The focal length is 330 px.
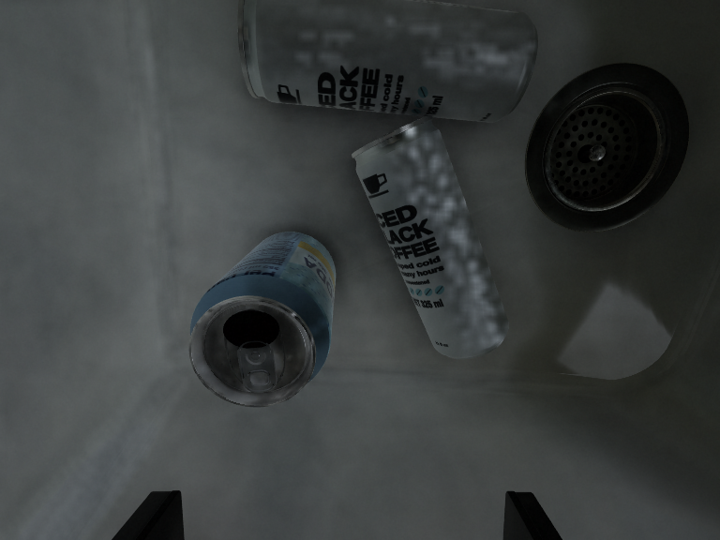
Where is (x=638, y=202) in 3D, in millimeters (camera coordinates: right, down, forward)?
(212, -52, 252)

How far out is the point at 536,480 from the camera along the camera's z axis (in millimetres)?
202

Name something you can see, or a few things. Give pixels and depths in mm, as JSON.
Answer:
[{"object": "sink strainer", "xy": [611, 124], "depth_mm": 257}, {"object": "can", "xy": [452, 288], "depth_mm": 207}]

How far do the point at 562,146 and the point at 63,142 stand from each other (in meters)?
0.32

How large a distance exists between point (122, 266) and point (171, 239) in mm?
48

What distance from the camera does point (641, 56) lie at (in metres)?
0.22

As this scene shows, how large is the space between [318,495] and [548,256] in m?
0.23

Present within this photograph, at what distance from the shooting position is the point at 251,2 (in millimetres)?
165

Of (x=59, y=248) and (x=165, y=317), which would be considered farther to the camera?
(x=165, y=317)

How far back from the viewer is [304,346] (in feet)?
0.49

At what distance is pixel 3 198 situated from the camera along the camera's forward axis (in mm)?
127

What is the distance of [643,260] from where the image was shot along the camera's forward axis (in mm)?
264

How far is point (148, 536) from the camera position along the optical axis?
75mm

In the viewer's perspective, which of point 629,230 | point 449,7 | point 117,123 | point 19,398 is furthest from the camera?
point 629,230

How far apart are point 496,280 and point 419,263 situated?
0.10 m

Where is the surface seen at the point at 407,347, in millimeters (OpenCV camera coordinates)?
(40, 65, 281)

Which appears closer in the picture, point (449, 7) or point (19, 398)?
point (19, 398)

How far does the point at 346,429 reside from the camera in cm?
22.7
